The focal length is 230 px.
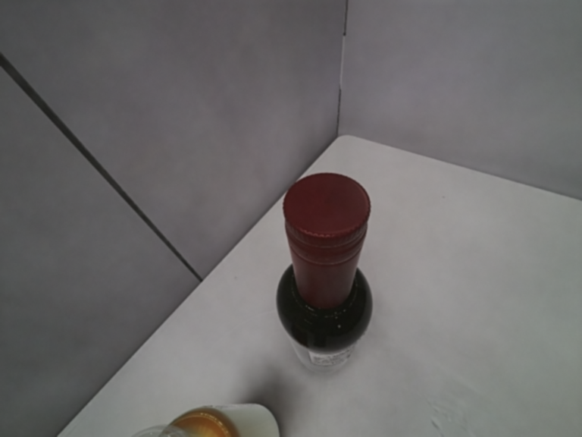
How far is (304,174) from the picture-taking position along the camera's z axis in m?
0.437

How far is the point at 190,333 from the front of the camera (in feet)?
0.926

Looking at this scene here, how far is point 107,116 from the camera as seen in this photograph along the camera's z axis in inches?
6.31

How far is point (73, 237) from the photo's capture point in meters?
0.174

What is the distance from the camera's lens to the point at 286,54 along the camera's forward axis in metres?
0.286

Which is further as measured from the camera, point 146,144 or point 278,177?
point 278,177

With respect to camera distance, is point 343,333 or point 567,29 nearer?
point 343,333

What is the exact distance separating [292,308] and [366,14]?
0.425 meters

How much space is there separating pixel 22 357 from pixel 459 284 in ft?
1.402

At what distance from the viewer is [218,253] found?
0.329 m

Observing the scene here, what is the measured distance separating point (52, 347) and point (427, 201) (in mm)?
470

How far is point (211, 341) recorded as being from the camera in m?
0.274

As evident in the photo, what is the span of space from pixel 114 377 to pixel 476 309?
41.7cm

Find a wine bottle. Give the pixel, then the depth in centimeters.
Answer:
(313,325), 12.3 centimeters

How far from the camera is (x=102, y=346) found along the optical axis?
23.5 cm

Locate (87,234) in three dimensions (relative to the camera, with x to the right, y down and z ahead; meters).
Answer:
(-0.157, 0.012, 0.181)

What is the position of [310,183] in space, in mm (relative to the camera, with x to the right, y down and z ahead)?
(7, -13, 83)

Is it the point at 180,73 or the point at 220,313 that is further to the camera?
the point at 220,313
